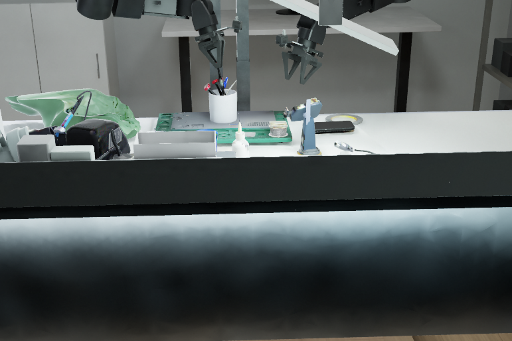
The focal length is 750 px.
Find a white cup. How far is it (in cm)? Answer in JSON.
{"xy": [228, 113], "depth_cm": 225.5}
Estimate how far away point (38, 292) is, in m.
1.882
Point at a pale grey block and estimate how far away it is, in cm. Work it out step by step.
Position in the image: (60, 155)
Endpoints: (49, 153), (94, 152)
Apparent size = √((94 − 49)² + (153 − 152)²) = 45 px
Actual size ≈ 10.0 cm
Distance from the camera = focal length × actual size / apparent size = 750 × 10.0 / 45 = 166.7 cm
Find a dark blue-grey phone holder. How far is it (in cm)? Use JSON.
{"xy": [306, 109], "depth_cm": 201.7}
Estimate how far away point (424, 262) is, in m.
1.875
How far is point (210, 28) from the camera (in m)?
2.200
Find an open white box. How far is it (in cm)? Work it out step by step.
Position in the image: (149, 142)
Endpoints: (133, 145), (215, 144)
Apparent size = √((215 − 133)² + (145 − 144)²) = 82 px
Actual size ≈ 18.9 cm
Distance from the camera = focal length × actual size / apparent size = 750 × 18.9 / 82 = 172.9 cm
